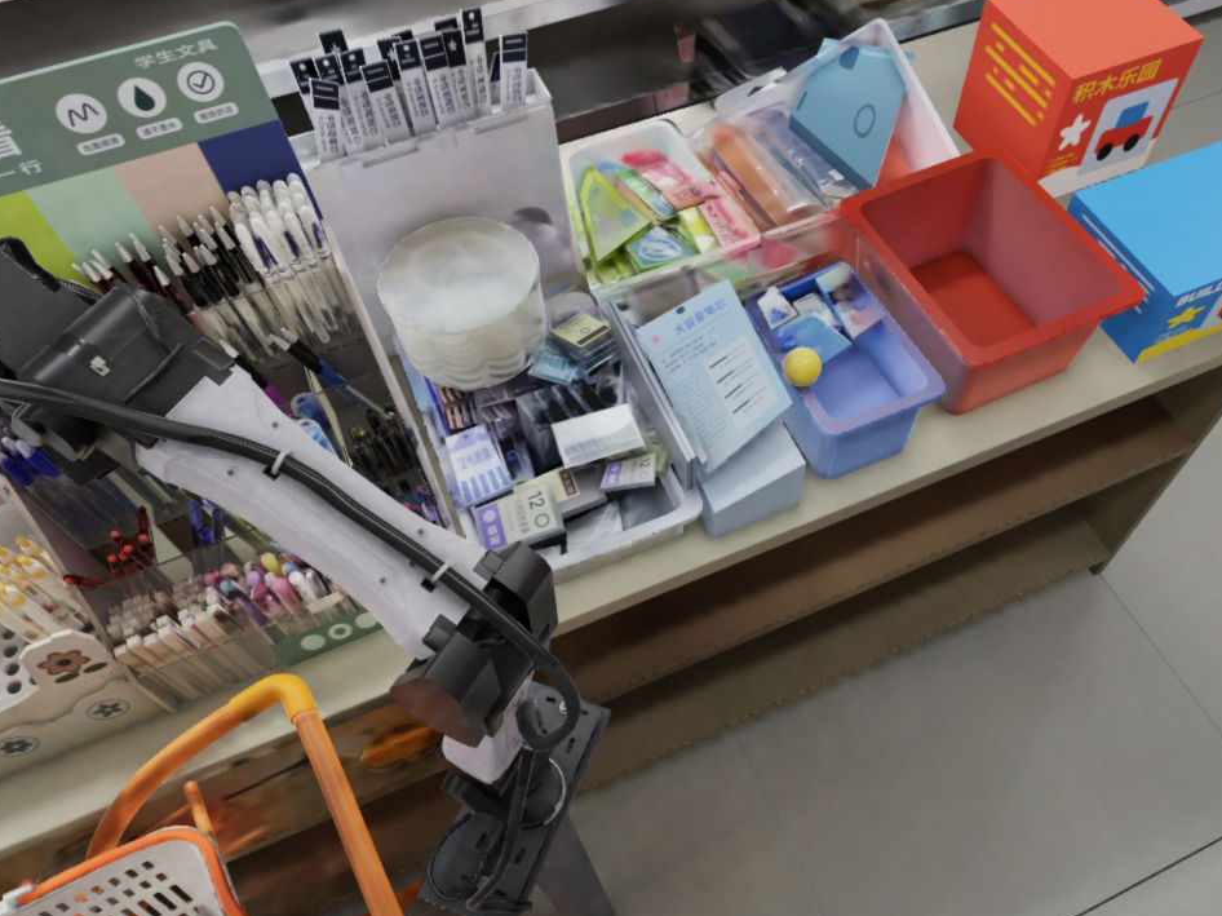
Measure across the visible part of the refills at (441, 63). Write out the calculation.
True size ~ 22.5 cm
Edge pixels: (303, 103), (526, 39)
Apparent size = sqrt((526 - 303)**2 + (103 - 39)**2) = 232 px
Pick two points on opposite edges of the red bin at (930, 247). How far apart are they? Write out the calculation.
True size ~ 29.5 cm
Edge pixels: (928, 167), (1058, 373)
Apparent size = sqrt((1058 - 928)**2 + (373 - 167)**2) = 244 px
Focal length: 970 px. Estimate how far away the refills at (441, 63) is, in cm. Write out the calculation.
Depth = focal length * true size / apparent size = 970 * 22.5 / 232 = 94.1 cm
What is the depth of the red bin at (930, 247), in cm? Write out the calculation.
Depth = focal length * true size / apparent size = 970 * 29.5 / 244 = 117.3 cm
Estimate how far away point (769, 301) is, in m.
1.092
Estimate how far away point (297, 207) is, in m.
0.806
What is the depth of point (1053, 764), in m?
1.725
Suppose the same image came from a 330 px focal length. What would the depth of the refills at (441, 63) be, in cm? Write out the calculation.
Depth = focal length * true size / apparent size = 330 * 22.5 / 232 = 32.0 cm
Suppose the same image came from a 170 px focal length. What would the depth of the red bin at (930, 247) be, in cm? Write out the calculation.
Depth = focal length * true size / apparent size = 170 * 29.5 / 244 = 20.6 cm
